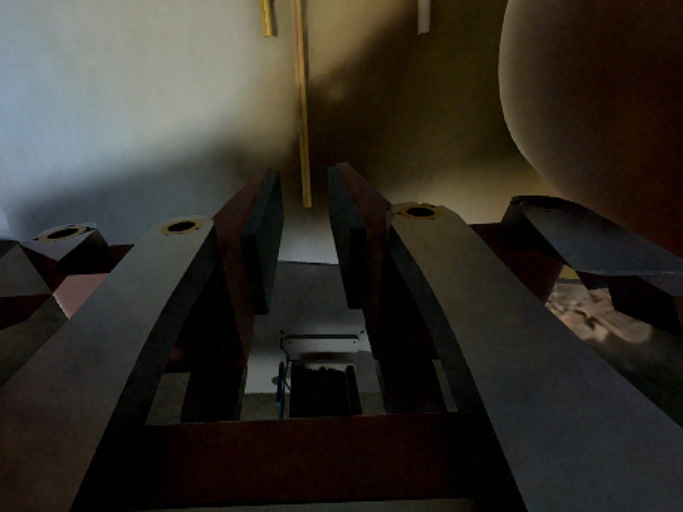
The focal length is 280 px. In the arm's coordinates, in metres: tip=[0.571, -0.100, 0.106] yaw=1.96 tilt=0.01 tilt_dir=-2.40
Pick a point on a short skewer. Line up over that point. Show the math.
Short skewer: at (298, 64)
Where the gripper would land: (305, 180)
Error right in the picture: about 0.000 m
Error up in the picture: about 0.042 m
Picture right, in the arm's axes = (cos(yaw), sin(yaw)) = (cos(1.96), sin(1.96)) = (-0.379, 0.925)
Picture up, in the arm's axes = (-sin(yaw), cos(yaw)) = (-0.925, -0.379)
Move = error right * picture right + error up * picture up = 0.000 * (-0.379, 0.925) + 0.042 * (-0.925, -0.379) = (-0.039, -0.016) m
New position = tip + move = (0.571, -0.100) + (-0.039, -0.016) = (0.532, -0.116) m
Distance to move = sqrt((-0.039)^2 + (-0.016)^2) = 0.042 m
Lined up to begin with (within 0.02 m)? 0.042 >= 0.02, so no
